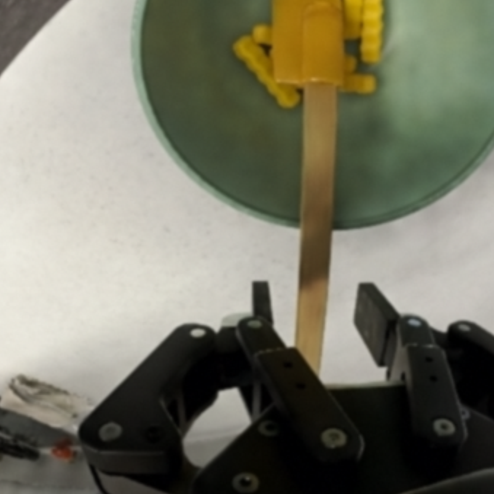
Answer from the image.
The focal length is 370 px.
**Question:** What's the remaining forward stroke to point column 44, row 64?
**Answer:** 77 mm.

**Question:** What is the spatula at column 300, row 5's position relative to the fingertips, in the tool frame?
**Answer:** Left by 2 mm / up by 143 mm / forward by 39 mm.

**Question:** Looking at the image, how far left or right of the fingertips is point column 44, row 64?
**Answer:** Left by 163 mm.

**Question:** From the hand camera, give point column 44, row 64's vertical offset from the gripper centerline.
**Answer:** Up by 130 mm.

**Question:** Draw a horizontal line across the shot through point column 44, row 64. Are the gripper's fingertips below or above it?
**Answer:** Below.

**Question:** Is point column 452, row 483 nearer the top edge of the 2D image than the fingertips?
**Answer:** No.

